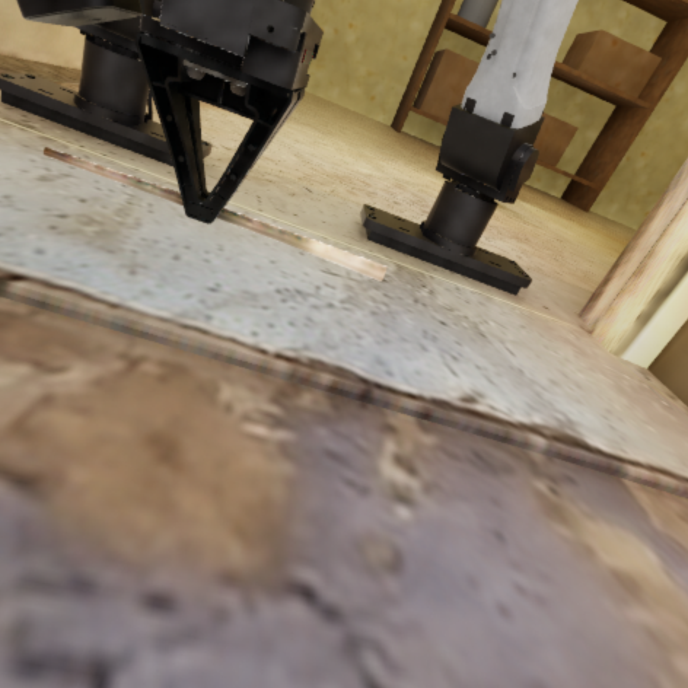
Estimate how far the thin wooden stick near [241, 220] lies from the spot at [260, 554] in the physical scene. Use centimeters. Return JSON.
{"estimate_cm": 15.9}
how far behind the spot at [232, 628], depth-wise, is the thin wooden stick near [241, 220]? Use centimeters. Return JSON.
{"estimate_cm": 10.4}
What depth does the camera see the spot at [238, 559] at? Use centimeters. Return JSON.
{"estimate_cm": 15.4}
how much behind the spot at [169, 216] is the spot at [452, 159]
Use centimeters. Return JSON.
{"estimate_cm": 11.9}
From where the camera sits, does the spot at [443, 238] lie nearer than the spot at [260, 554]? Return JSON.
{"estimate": false}
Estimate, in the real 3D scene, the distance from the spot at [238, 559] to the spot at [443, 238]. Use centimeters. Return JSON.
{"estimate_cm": 41.3}
